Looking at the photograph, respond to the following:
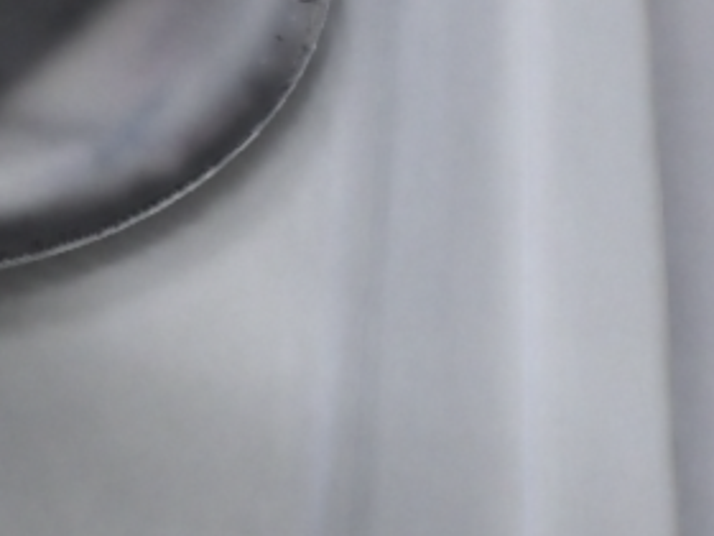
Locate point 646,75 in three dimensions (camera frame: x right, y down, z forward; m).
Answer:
(0.023, -0.015, 0.137)

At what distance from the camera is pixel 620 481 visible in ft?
0.378

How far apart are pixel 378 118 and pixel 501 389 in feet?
0.140

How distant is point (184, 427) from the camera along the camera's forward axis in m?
0.137

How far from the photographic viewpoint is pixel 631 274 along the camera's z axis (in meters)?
0.125

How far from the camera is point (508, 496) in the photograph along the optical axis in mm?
115

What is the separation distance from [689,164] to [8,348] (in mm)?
75

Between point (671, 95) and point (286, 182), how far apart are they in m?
0.049

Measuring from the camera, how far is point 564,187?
0.420 feet

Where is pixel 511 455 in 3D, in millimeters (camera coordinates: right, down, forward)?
(10, 12, 116)

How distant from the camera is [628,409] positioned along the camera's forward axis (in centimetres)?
11.8

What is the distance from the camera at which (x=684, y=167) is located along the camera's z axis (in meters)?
0.176

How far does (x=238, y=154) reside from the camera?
153mm

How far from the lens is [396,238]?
143 mm

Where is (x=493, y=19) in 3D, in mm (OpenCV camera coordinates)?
(11, -20, 141)
